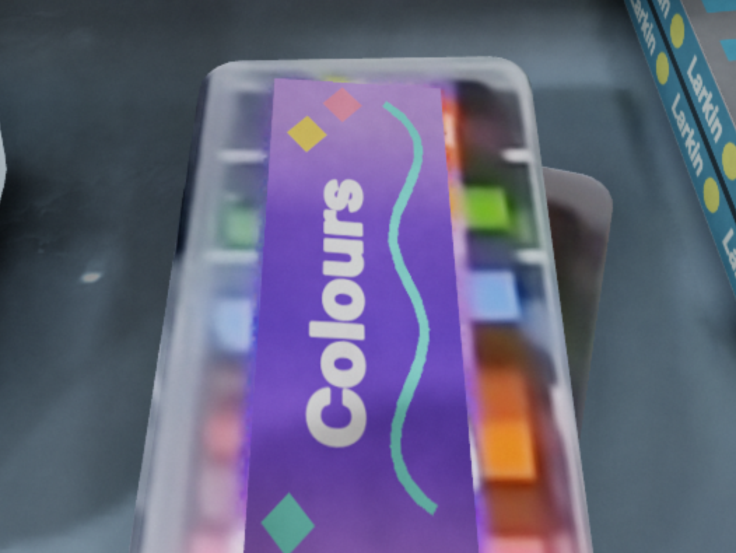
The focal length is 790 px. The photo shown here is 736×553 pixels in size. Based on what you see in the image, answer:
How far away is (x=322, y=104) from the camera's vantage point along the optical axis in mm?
175

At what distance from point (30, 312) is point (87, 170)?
0.165ft

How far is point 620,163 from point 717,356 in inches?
2.63

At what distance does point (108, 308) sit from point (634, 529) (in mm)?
150

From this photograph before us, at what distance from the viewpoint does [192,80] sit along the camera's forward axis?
0.265 m

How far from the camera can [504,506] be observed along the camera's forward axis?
130 mm

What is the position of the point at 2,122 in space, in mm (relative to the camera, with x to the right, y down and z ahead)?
(-119, -50, 258)

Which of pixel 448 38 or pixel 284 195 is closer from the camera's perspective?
pixel 284 195

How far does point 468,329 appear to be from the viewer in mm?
147

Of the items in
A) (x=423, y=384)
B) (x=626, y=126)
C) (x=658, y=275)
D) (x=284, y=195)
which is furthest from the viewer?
(x=626, y=126)

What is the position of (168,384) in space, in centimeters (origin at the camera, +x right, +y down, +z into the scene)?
(-3.6, 1.9, 14.3)

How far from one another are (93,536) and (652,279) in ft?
0.531

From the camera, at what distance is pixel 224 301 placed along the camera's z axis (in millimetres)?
151

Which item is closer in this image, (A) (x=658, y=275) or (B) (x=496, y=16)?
(A) (x=658, y=275)

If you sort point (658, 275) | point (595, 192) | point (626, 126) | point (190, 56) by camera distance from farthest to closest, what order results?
point (190, 56) > point (626, 126) > point (658, 275) > point (595, 192)

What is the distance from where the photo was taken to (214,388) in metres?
0.143

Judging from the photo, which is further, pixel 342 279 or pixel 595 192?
pixel 595 192

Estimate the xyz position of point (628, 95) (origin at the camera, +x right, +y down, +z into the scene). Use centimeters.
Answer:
(8.5, -5.9, 25.5)

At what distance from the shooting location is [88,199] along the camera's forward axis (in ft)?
0.794

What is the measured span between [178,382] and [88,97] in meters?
0.155

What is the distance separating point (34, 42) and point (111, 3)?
0.030 m

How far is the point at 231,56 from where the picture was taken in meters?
0.270

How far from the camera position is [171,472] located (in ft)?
0.444
